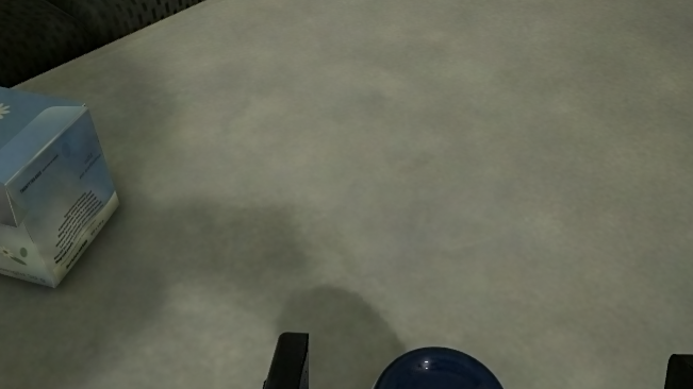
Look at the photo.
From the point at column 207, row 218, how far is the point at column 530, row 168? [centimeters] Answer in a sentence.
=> The straight-line distance between the point at column 207, row 218 and the point at column 530, row 168 is 22.1 centimeters.
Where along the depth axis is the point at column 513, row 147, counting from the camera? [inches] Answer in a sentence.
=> Looking through the camera, the point at column 513, row 147 is about 17.8 inches away.
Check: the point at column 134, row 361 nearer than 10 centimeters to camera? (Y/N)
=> N
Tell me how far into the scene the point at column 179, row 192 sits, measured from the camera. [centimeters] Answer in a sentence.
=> In camera coordinates, the point at column 179, row 192 has a depth of 41.3 centimeters.
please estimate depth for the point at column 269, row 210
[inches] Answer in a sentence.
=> The distance between the lens and the point at column 269, row 210 is 15.9 inches.
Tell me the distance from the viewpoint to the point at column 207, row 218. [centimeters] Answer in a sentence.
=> The estimated depth of the point at column 207, row 218 from the camera is 39.8 centimeters.
